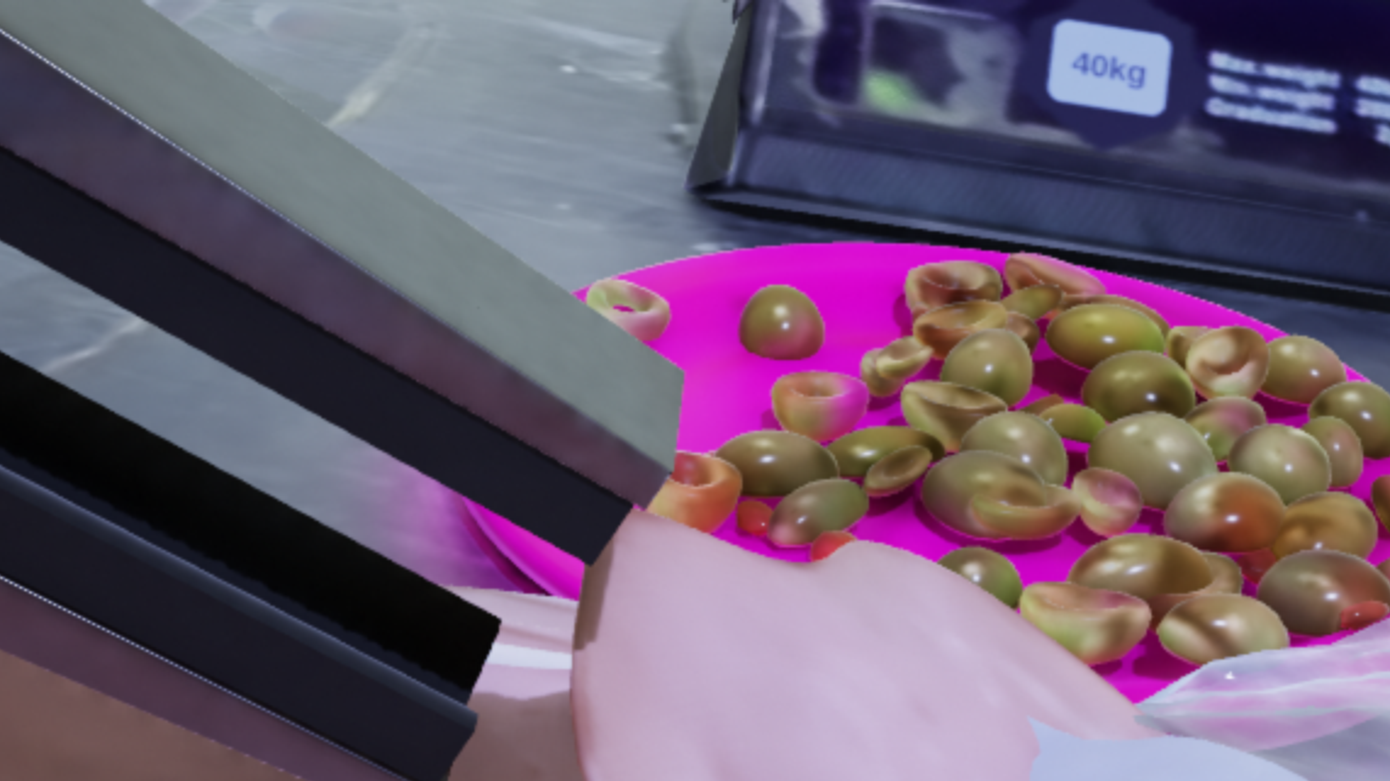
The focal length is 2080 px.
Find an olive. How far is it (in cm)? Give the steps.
Pixel: (794, 327)
Edges: (740, 322), (822, 322)
Apparent span = 822 - 740 = 82 px
True span ~ 1.6 cm
Depth = focal length * true span / apparent span = 2080 * 1.6 / 82 = 40.6 cm
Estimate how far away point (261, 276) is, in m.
0.166
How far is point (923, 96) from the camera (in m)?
0.458
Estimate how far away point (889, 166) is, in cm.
45.6
